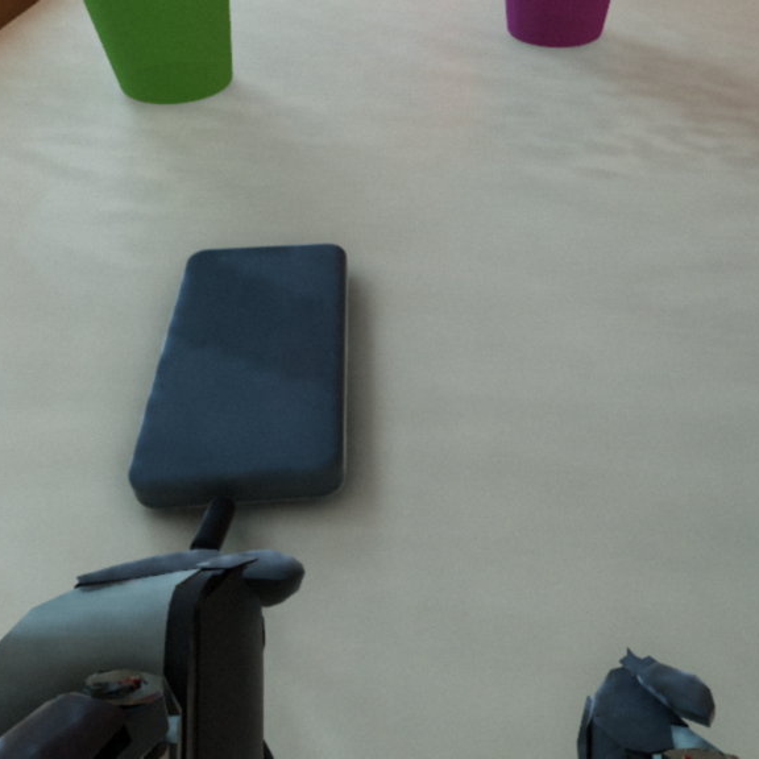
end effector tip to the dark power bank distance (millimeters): 142
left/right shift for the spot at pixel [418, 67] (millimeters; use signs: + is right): -15
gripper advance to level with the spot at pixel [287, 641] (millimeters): 56
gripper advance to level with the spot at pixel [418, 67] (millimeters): 304
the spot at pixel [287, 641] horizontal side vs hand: left
